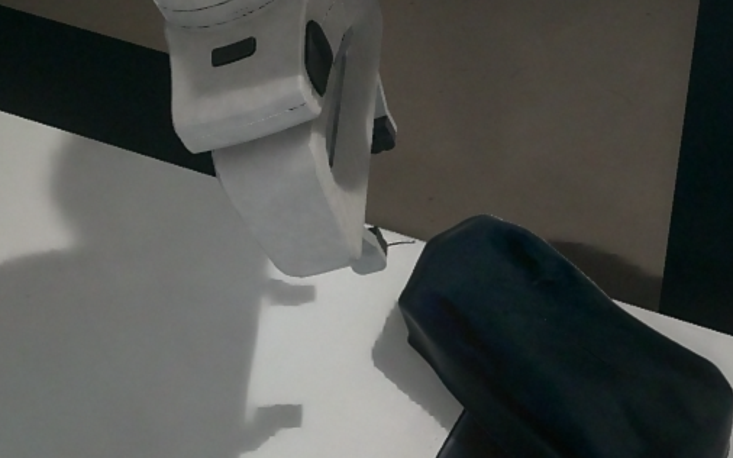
As far as I can tell, the point at (614,13) is 2.341 meters from the camera.
The depth of the black pencil case at (542,342) is 0.638 meters.
From the viewpoint of this photo, the point at (355,305) is 0.744 meters away.
The image puts the point at (242,58) at a depth of 0.513 meters.
The camera's distance to the point at (373,6) comes out to 0.666 meters.
The point at (659,429) has a depth from the camera of 0.602 meters.
The estimated depth of the point at (407,419) from the camera is 0.675 meters.
From where the picture was taken, the point at (526,332) is about 0.643 meters away.
